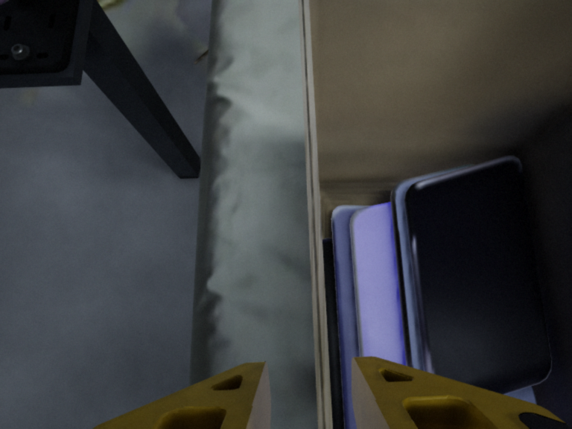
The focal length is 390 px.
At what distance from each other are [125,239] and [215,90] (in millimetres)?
527

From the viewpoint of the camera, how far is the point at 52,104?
2.855ft

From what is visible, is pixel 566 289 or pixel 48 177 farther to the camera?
pixel 48 177

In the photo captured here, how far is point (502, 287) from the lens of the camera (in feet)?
0.759

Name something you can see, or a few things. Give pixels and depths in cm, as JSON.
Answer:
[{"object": "black phone", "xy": [491, 279], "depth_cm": 23.3}, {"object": "pale lavender phone", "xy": [387, 314], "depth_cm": 24.8}]

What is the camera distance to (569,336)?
0.216 metres

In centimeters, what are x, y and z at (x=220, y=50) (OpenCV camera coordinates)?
(-5.9, -14.9, 35.4)

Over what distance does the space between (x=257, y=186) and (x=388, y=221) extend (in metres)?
0.105

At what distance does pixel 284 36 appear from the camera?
13.64 inches

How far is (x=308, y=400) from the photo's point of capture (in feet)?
0.870

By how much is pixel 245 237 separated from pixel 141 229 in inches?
21.61

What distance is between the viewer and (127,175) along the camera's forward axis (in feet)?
2.672

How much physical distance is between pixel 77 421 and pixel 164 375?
6.67 inches

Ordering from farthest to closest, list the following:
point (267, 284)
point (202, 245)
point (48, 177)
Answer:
point (48, 177) > point (202, 245) > point (267, 284)

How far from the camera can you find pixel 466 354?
222mm

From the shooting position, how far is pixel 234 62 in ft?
1.123

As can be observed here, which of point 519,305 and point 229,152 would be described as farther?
point 229,152

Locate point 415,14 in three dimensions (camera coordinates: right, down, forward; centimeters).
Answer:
(4.9, -7.5, 14.7)
